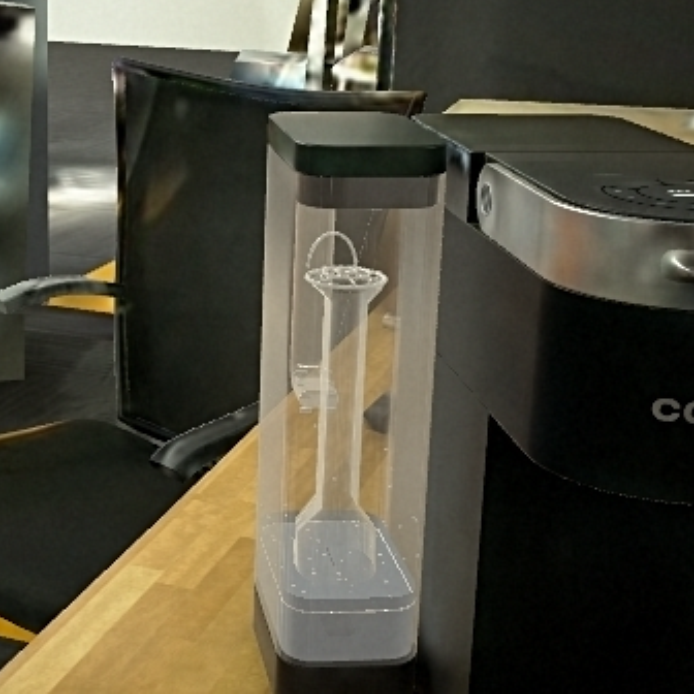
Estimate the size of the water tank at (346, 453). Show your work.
True size ~ 26.1 cm
Endpoints: (340, 666), (356, 178)
Size in pixels = sqrt((356 - 340)**2 + (666 - 178)**2) = 488 px
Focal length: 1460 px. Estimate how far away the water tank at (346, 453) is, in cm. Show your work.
Distance from the camera = focal length * true size / size in pixels = 1460 * 26.1 / 488 = 78.1 cm
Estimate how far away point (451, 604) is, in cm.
73.9
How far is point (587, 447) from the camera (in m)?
0.588
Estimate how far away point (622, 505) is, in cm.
69.3
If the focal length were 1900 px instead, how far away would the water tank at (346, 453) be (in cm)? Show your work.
Distance from the camera = focal length * true size / size in pixels = 1900 * 26.1 / 488 = 101.6 cm
